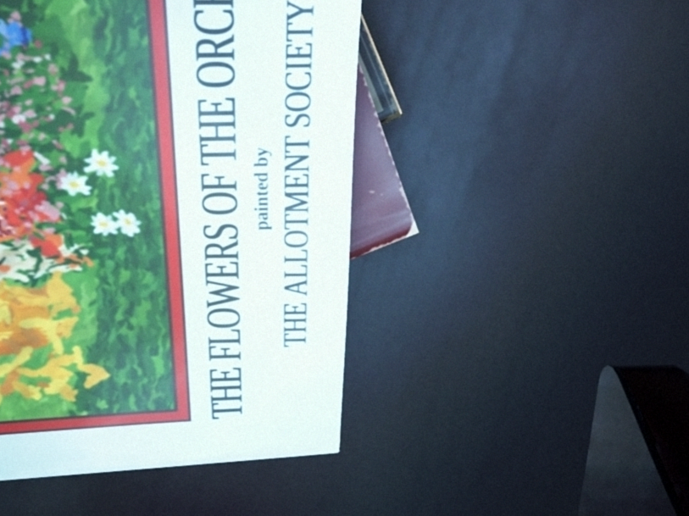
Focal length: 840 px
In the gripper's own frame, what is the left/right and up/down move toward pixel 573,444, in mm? 75 millimeters right, 118 millimeters down
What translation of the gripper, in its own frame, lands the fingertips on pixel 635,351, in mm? 90 millimeters right, 86 millimeters down, 135 millimeters forward
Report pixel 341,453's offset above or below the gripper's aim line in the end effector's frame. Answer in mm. 111 millimeters down
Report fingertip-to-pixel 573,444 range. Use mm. around 193 millimeters
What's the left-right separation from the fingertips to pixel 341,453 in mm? 7 millimeters right
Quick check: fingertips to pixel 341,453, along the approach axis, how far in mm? around 122 millimeters
